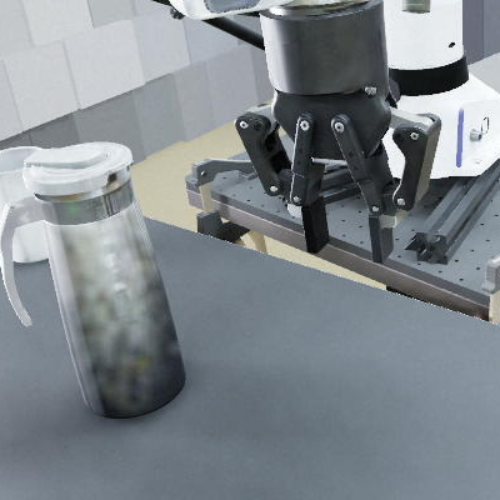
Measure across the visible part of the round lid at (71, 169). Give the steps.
Real span ≈ 8.7 cm
Opposite edges: (22, 177), (132, 160)
Span in pixels = √((132 − 22)² + (177 − 160)²) = 111 px
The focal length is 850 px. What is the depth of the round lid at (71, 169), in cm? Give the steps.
Distance from the camera = focal length × real span / span in pixels = 850 × 8.7 / 111 = 66.6 cm
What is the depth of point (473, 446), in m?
0.70
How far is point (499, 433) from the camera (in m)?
0.72
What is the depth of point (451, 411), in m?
0.75
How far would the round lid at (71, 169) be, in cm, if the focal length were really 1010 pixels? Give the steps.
Distance from the camera = focal length × real span / span in pixels = 1010 × 8.7 / 111 = 79.2 cm
